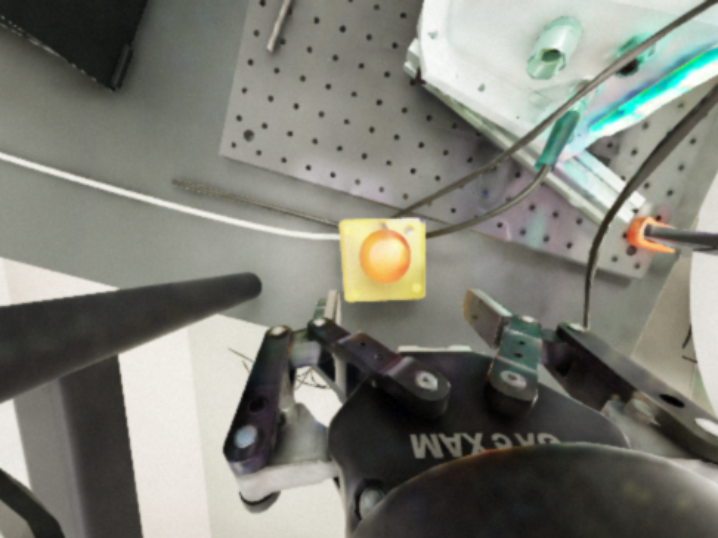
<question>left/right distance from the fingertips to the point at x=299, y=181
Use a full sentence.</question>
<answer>The sideways correction needed to align the end effector with the point at x=299, y=181 is 90 mm to the left.</answer>
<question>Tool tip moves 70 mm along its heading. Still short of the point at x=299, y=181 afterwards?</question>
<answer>yes</answer>
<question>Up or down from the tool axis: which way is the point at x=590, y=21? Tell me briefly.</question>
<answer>Move the gripper up.</answer>
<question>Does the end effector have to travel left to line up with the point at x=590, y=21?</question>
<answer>no</answer>
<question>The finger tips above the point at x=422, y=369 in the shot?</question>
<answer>Yes.</answer>
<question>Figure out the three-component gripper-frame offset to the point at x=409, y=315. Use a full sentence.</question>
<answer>In the end effector's own frame, reaching the point at x=409, y=315 takes a move of 31 mm to the right, 61 mm down and 69 mm forward.</answer>
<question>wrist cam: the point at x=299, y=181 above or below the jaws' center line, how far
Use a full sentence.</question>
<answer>The up/down move of the end effector in its own frame that lines it up with the point at x=299, y=181 is 78 mm up.</answer>
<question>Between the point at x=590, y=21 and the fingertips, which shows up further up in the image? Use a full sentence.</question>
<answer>The point at x=590, y=21 is further up in the image.</answer>
